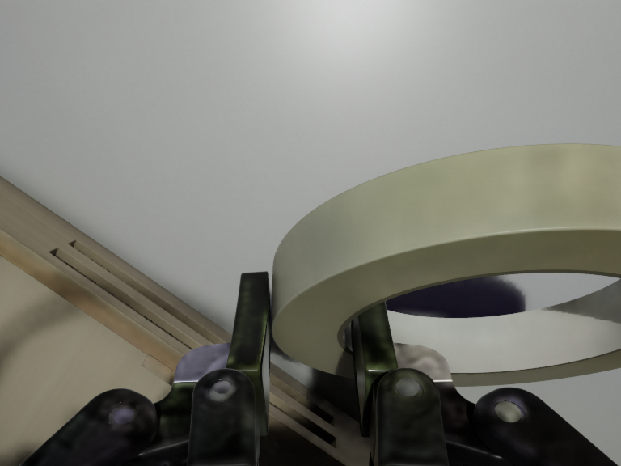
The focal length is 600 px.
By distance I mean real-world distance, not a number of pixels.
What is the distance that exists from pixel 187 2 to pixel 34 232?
122mm

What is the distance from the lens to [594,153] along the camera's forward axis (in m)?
0.109

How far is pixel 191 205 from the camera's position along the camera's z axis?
0.930 feet

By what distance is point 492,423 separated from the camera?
0.109 m

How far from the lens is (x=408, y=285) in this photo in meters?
0.122

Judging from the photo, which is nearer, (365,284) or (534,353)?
(365,284)

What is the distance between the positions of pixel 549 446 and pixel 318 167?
0.631ft

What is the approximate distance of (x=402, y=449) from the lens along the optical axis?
0.104 m

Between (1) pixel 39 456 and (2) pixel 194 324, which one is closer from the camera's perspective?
(1) pixel 39 456

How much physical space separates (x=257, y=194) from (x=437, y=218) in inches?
7.15

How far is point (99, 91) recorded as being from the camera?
0.904ft

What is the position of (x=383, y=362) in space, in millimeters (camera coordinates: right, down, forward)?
(15, 27, 126)

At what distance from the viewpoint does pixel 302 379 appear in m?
0.296

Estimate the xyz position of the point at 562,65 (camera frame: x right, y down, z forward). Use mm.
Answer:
(114, -75, 274)

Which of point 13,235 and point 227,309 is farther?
point 227,309

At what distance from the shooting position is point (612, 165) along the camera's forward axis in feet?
0.354

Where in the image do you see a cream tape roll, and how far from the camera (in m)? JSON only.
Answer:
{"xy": [446, 220], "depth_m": 0.107}

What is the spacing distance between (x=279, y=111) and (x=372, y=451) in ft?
0.603
